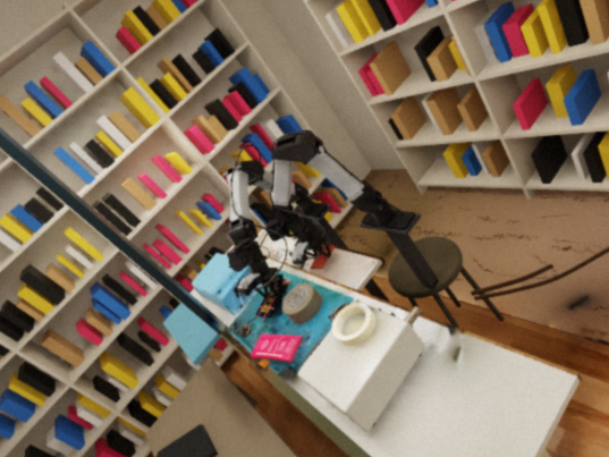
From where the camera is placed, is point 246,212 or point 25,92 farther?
point 25,92

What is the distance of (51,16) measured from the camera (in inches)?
80.94

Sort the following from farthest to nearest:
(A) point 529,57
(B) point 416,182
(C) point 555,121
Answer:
(B) point 416,182 → (C) point 555,121 → (A) point 529,57

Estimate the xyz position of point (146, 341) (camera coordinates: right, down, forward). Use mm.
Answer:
(-964, 693, 2383)

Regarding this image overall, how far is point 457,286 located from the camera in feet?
6.64

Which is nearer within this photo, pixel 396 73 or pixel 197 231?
pixel 396 73

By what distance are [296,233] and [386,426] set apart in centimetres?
70.1

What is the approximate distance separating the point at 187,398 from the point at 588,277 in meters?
1.88

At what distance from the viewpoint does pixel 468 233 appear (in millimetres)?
2238

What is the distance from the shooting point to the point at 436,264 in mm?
1562

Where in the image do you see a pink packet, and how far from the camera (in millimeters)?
[275,346], 1209 millimeters

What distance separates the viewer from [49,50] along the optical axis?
2067 mm

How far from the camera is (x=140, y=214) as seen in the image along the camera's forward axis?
237.8 cm

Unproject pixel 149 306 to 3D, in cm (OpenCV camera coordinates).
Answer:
(-99.9, 50.2, 250.8)

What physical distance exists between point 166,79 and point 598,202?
2255 millimetres

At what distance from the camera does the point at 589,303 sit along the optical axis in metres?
1.61

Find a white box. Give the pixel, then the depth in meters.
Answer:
[375,365], 0.835 meters

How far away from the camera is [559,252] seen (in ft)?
6.03

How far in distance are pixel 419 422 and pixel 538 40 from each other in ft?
4.94
